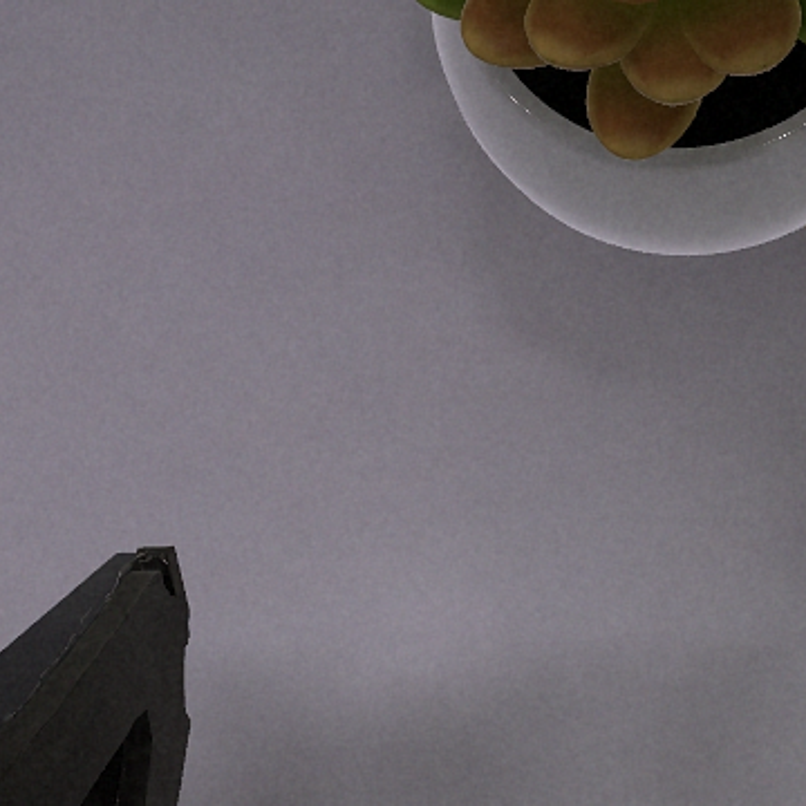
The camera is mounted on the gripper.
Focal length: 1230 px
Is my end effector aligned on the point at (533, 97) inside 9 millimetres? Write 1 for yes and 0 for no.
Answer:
0
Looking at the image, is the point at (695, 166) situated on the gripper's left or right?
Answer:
Right.
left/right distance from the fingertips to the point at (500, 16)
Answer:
Left 3 millimetres.
